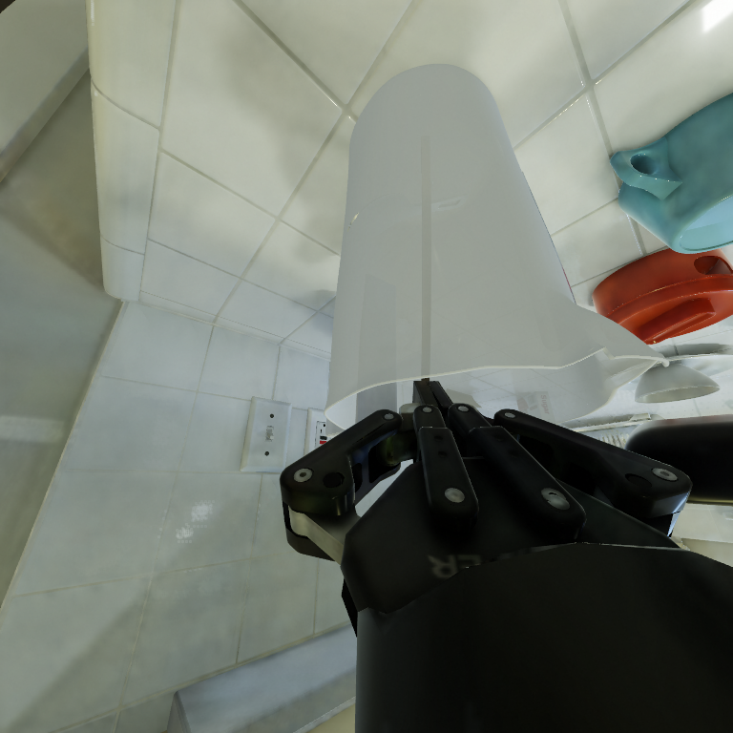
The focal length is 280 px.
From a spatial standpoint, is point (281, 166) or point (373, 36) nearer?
point (373, 36)

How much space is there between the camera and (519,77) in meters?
0.17

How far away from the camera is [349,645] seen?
39.2 centimetres

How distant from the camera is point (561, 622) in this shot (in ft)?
0.10

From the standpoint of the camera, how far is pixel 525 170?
22.6 cm

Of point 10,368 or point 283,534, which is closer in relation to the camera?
point 10,368

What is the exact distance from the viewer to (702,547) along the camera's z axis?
113.7 cm

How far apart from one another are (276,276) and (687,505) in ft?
6.11

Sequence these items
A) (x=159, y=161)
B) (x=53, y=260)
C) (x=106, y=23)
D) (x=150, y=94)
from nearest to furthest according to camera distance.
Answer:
1. (x=106, y=23)
2. (x=150, y=94)
3. (x=159, y=161)
4. (x=53, y=260)

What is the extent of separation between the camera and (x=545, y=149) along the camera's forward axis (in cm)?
21.1

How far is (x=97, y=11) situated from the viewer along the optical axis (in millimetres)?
149

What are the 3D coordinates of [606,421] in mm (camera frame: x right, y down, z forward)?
(1021, 233, 1173)

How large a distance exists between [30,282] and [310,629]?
0.59 meters

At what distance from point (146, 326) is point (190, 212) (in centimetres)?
21.3

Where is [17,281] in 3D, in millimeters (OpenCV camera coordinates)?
(-413, -101, 326)

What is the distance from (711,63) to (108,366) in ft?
1.96

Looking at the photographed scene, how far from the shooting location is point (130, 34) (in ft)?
0.51
